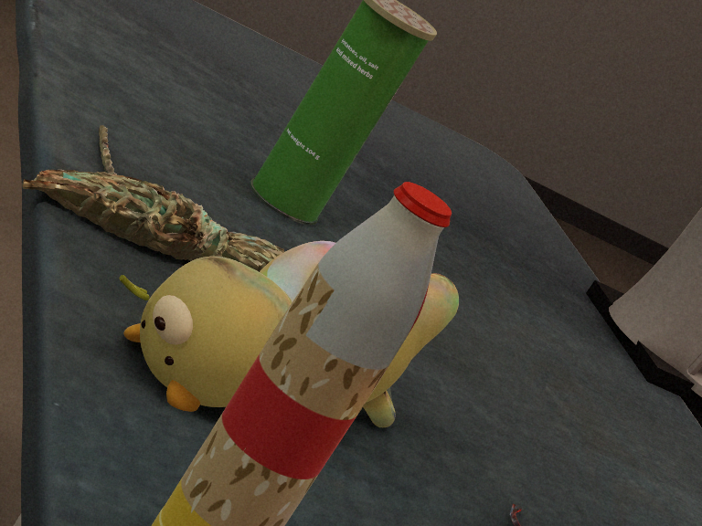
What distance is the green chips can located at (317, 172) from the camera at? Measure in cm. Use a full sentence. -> Measured from the camera, the green chips can located at (317, 172) is 130.7 cm away.
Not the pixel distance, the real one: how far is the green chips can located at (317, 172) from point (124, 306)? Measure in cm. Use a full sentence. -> The real-world distance between the green chips can located at (317, 172) and point (124, 306) is approximately 33.7 cm.
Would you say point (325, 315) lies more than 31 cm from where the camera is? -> yes
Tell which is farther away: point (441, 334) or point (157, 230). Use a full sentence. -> Of point (441, 334) and point (157, 230), the one farther from the camera is point (441, 334).
